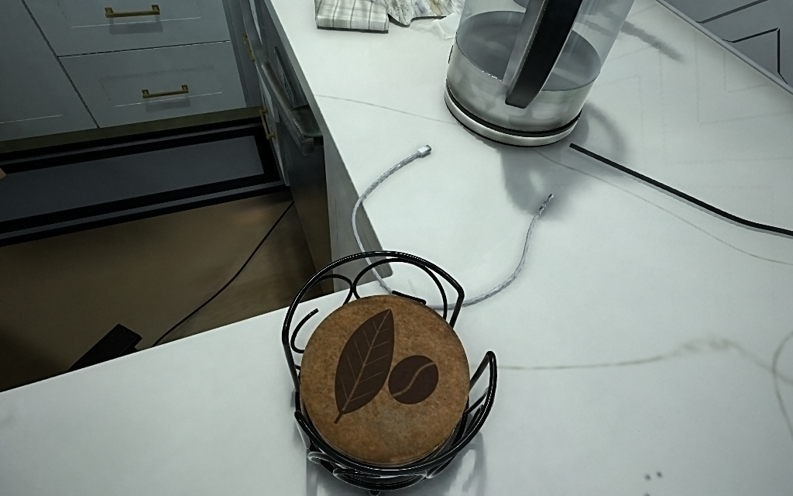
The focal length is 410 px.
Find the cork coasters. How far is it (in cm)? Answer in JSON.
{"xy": [405, 357], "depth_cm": 24.5}
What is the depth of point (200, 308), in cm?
127.0
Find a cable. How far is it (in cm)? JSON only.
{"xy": [524, 254], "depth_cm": 35.8}
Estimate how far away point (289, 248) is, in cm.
143.9
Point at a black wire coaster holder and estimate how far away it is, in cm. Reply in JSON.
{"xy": [363, 468], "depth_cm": 18.0}
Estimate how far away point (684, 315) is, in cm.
34.1
